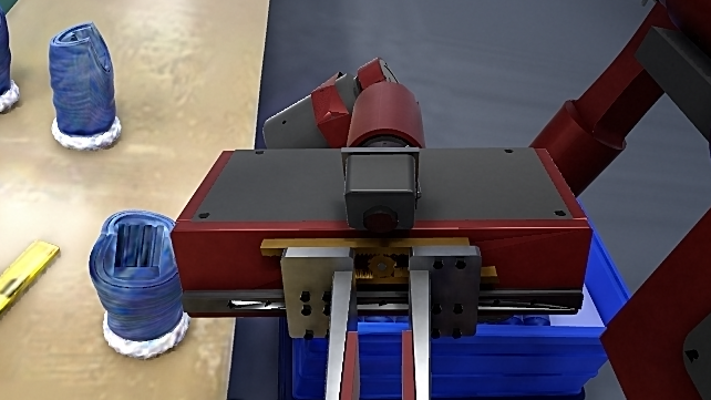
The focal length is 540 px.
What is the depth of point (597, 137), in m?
0.514
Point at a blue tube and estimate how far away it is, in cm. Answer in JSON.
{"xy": [70, 61], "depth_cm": 58.1}
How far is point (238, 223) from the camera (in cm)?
20.8
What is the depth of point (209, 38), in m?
0.916
